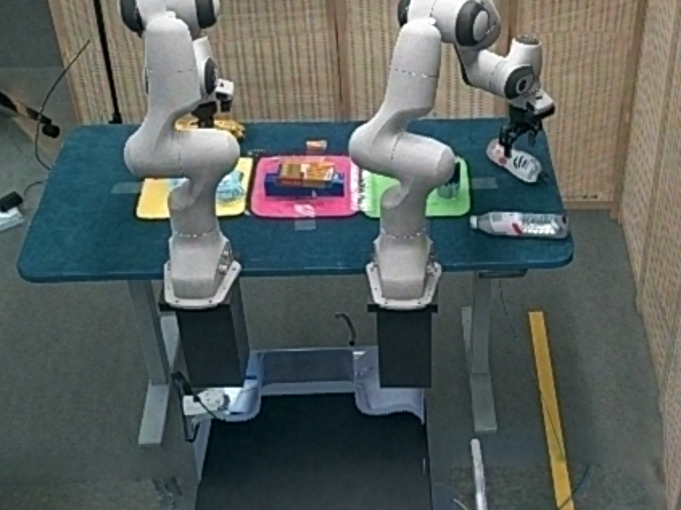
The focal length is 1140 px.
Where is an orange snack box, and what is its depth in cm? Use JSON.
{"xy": [297, 176], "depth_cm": 305.6}
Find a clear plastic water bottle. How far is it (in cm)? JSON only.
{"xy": [504, 219], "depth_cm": 297.8}
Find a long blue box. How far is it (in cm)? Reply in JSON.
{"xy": [279, 192], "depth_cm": 309.9}
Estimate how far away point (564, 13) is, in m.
3.749
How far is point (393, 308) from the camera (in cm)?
275.4
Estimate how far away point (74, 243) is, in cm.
293.9
